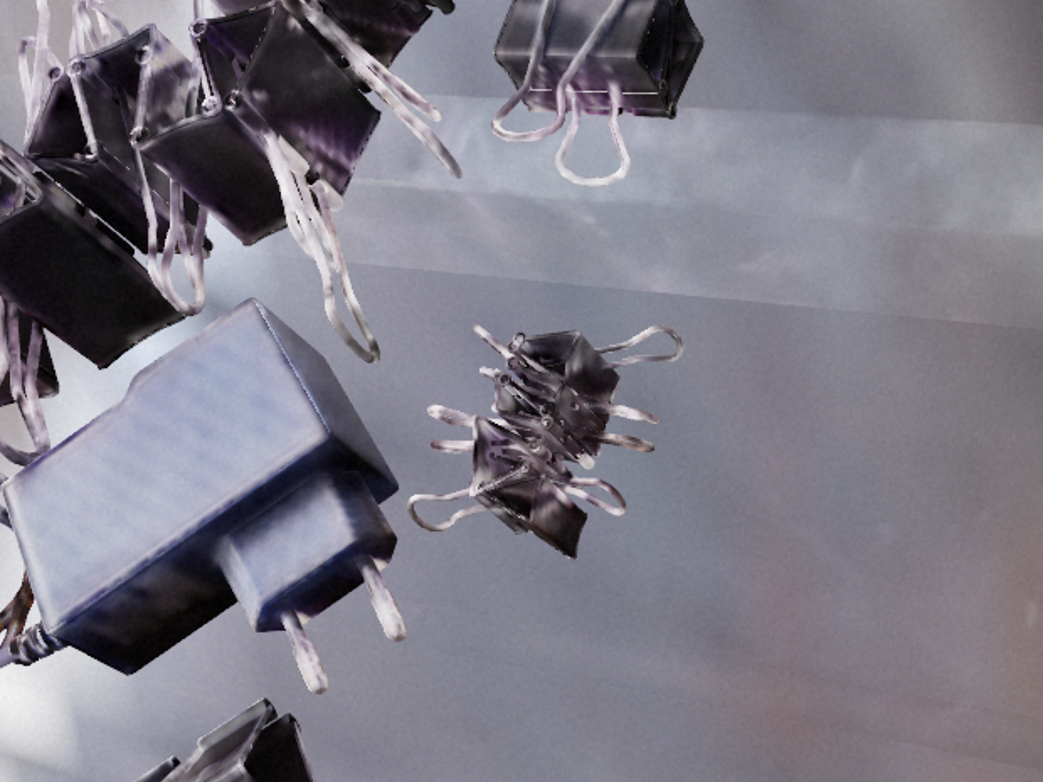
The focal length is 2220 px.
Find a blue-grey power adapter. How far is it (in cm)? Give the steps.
Pixel: (169, 466)
Edge pixels: (6, 507), (396, 491)
Span in the image = √((396 − 6)² + (507 − 491)²) = 390 px
Actual span ≈ 7.6 cm
Depth = focal length × actual span / span in the image = 2220 × 7.6 / 390 = 43.3 cm
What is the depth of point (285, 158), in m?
0.431
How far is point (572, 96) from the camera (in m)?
0.435
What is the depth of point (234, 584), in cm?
41.8
